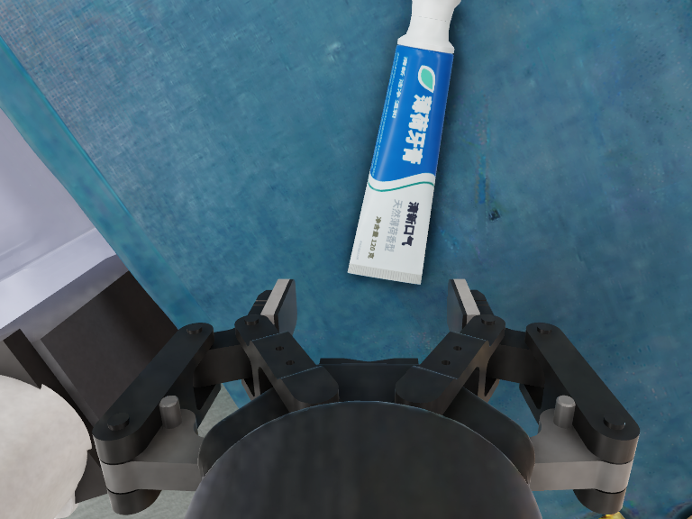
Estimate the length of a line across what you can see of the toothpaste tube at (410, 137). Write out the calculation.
Physical size ≈ 4.3 cm
Edge pixels: (378, 133), (440, 142)
Apparent size = √((440 − 378)² + (142 − 133)²) = 63 px
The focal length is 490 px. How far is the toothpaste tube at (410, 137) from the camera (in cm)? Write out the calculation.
Depth = focal length × physical size ÷ apparent size = 490 × 4.3 ÷ 63 = 33.4 cm
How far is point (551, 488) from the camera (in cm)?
12.4
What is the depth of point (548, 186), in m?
0.365
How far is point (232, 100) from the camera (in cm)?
34.5
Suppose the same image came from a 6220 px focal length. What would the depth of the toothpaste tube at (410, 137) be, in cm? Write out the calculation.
Depth = focal length × physical size ÷ apparent size = 6220 × 4.3 ÷ 63 = 424.5 cm
